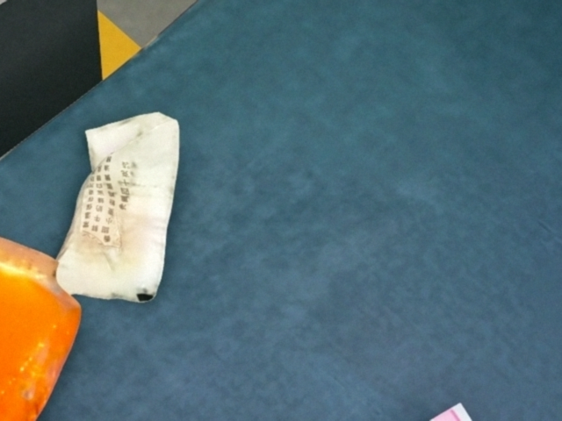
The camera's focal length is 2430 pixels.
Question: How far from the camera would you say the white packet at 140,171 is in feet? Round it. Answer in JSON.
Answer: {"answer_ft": 5}

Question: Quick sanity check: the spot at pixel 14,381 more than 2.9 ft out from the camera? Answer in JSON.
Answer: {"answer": true}

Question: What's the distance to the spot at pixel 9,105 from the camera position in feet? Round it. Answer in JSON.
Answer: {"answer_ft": 5}

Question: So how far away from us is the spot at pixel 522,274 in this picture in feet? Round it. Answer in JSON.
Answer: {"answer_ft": 5}

